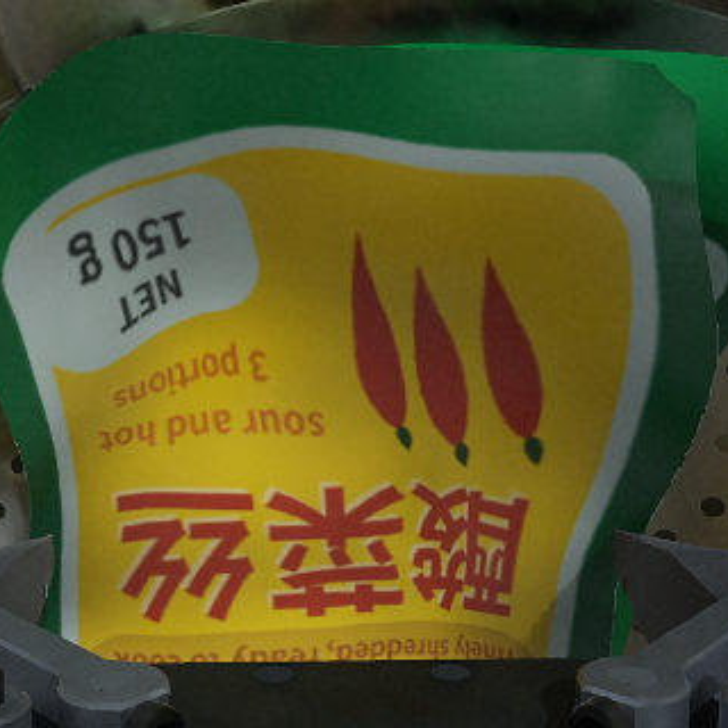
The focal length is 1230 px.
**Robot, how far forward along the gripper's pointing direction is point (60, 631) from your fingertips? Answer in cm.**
2.3 cm

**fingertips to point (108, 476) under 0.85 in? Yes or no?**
No

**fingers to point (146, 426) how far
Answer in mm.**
41 mm

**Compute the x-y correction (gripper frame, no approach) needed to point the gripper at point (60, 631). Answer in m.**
Left by 0.056 m, down by 0.031 m

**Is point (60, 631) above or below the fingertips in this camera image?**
Below

